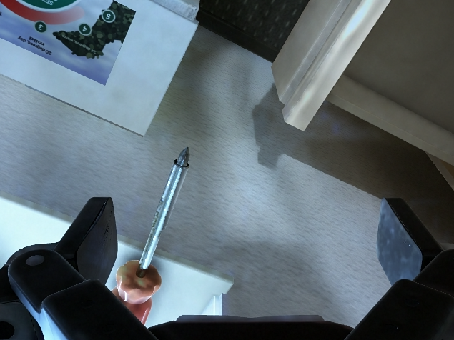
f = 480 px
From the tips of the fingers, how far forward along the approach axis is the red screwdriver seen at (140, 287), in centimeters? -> The red screwdriver seen at (140, 287) is 10.8 centimeters ahead.
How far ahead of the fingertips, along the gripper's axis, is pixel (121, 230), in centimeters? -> 15.9 centimeters ahead.
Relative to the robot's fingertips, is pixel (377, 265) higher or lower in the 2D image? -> Pixel (377, 265) is lower in the 2D image.
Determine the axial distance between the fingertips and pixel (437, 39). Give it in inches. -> 13.5 inches in the pointing direction.
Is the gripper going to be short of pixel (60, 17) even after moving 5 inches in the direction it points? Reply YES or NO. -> YES
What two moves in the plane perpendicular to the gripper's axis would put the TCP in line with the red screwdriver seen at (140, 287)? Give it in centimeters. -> The sideways and vertical offset from the gripper's axis to the red screwdriver seen at (140, 287) is 6.7 centimeters to the left and 10.8 centimeters down.
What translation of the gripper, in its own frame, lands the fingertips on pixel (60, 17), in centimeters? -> In the gripper frame, the offset from the fingertips to pixel (60, 17) is 15.5 centimeters to the left, 4.8 centimeters up and 27.3 centimeters forward.
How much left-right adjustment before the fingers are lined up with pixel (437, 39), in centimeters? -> 19.4 centimeters to the right, approximately.
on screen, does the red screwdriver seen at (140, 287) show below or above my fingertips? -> The red screwdriver seen at (140, 287) appears below the fingertips in the shot.
